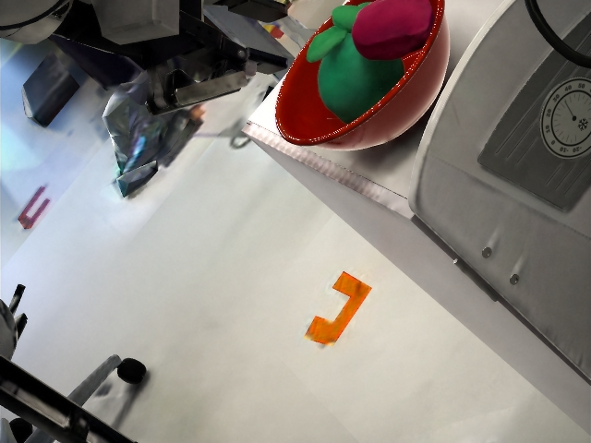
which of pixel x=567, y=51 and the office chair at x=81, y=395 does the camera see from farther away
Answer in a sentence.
Comparing pixel x=567, y=51 with the office chair at x=81, y=395, the object at greater depth is the office chair at x=81, y=395.
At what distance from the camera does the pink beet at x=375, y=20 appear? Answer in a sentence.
Along the camera's viewing axis, the pink beet at x=375, y=20 is 80.0 cm out.
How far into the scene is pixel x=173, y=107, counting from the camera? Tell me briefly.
Along the camera's viewing axis, pixel x=173, y=107 is 69.6 cm out.
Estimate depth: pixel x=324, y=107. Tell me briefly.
The depth of pixel x=324, y=107 is 89.7 cm.
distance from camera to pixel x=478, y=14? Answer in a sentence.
The estimated depth of pixel x=478, y=14 from the camera is 86.1 cm.
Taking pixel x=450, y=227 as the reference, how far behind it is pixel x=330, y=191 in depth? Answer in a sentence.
Pixel x=330, y=191 sits deeper in the scene than pixel x=450, y=227, by 18.2 cm.
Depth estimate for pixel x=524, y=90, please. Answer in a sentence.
From the viewpoint of this photo, pixel x=524, y=90 is 76.1 cm away.
